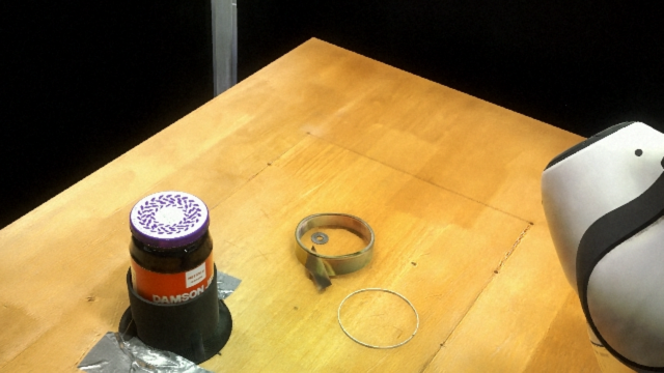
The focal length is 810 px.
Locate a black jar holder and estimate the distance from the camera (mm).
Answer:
[201, 320], 720 mm

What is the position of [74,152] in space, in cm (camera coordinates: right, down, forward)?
(-40.7, -5.3, 127.5)

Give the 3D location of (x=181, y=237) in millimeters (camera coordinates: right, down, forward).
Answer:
(-123, 42, 660)

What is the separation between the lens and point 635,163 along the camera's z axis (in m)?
0.497

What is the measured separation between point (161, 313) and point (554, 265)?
427 millimetres

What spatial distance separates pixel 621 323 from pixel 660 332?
1.9 cm

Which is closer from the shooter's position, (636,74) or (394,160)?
(394,160)

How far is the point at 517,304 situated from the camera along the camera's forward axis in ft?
2.700

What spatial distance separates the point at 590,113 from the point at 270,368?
696mm

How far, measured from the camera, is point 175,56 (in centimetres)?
137.9

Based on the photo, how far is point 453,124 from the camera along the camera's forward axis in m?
1.088

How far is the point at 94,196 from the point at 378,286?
1.103 ft

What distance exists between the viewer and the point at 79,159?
1292 millimetres

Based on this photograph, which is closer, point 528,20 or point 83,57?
point 528,20

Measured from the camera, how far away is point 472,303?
32.24 inches

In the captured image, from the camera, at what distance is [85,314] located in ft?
2.513

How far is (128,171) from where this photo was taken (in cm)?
94.9

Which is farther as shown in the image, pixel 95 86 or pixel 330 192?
pixel 95 86
